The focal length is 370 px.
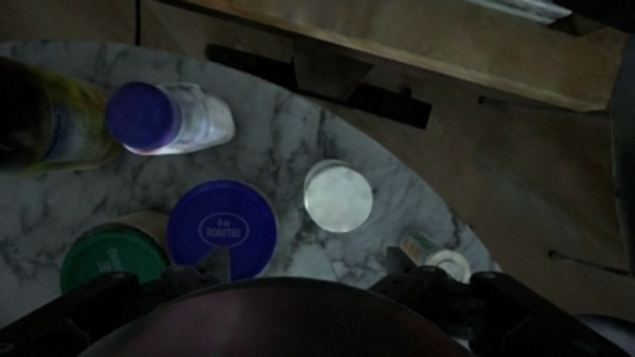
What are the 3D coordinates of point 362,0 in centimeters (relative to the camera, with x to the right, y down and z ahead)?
(4.6, -18.0, 37.1)

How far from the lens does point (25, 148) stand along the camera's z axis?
0.225 m

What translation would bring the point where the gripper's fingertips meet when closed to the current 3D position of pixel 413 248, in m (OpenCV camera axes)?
(0.089, 0.019, 0.136)

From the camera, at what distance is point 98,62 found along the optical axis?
0.342 meters

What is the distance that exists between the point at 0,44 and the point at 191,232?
0.259 metres

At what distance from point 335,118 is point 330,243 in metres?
0.123

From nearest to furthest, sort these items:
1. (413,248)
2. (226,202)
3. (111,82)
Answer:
(226,202)
(413,248)
(111,82)

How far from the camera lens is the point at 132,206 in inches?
13.94

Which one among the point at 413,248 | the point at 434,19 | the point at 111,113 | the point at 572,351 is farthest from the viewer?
the point at 434,19

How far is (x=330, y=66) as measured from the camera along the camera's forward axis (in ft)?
2.058

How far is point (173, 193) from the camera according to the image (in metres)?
0.354

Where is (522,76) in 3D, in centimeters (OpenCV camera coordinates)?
(21.4, -10.7, 38.2)

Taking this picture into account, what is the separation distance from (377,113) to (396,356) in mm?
985

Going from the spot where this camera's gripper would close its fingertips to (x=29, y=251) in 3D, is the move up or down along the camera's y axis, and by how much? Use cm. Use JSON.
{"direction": "down", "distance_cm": 2.8}

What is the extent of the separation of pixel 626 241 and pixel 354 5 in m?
0.669

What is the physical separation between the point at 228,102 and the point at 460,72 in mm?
245

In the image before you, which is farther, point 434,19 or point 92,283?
point 434,19

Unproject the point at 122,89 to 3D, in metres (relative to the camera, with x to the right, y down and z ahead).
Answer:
(-0.113, -0.051, 0.212)

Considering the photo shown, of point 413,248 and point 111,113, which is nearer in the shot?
point 111,113

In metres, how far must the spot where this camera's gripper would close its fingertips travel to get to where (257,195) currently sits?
0.116

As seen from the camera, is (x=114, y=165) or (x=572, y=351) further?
(x=114, y=165)

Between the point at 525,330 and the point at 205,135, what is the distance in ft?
0.730

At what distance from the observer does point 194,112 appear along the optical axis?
0.787 ft

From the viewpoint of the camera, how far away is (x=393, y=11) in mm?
373

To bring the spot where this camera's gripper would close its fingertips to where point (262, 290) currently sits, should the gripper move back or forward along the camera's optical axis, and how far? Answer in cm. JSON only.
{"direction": "back", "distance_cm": 14.2}

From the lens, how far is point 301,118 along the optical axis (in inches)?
13.87

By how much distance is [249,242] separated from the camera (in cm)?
29.4
